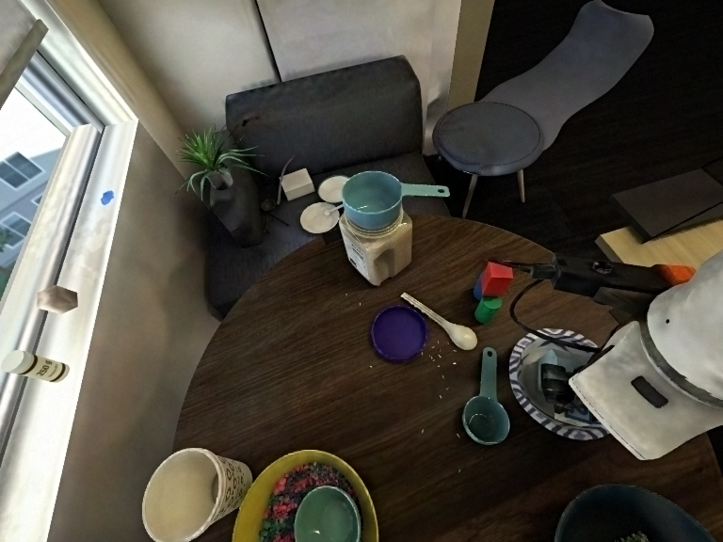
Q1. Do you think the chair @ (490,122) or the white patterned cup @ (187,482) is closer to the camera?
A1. The white patterned cup.

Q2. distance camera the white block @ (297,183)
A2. Roughly 156.2 cm.

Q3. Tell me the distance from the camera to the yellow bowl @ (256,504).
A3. Roughly 41.0 cm.

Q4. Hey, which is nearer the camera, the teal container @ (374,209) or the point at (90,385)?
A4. The teal container @ (374,209).

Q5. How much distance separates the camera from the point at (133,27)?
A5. Roughly 133.3 cm.

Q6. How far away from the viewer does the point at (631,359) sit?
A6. Roughly 23.1 cm.

